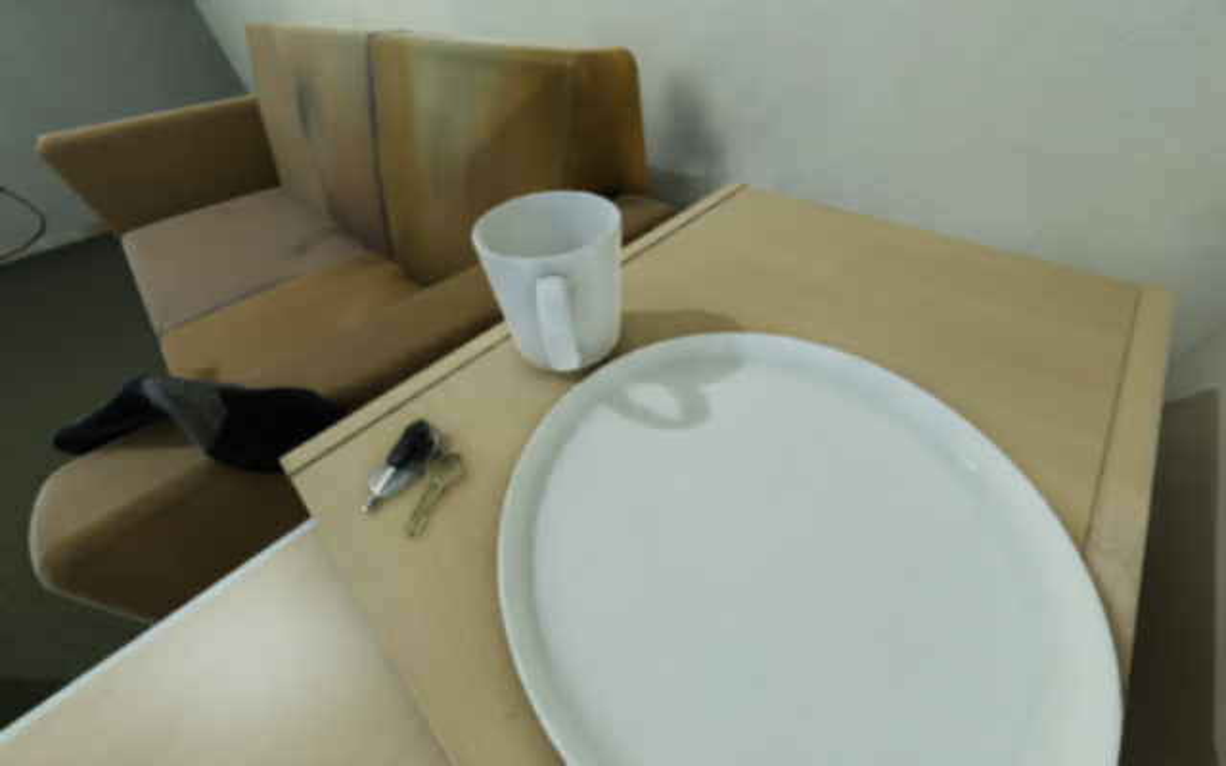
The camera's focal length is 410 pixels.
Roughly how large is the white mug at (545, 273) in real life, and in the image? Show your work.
Real size ≈ 12.4 cm
Edge pixels: (545, 191), (545, 369)
Apparent size = 369 - 191 = 178 px
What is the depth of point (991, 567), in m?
0.193
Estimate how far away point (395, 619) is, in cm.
20.2
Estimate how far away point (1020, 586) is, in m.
0.187
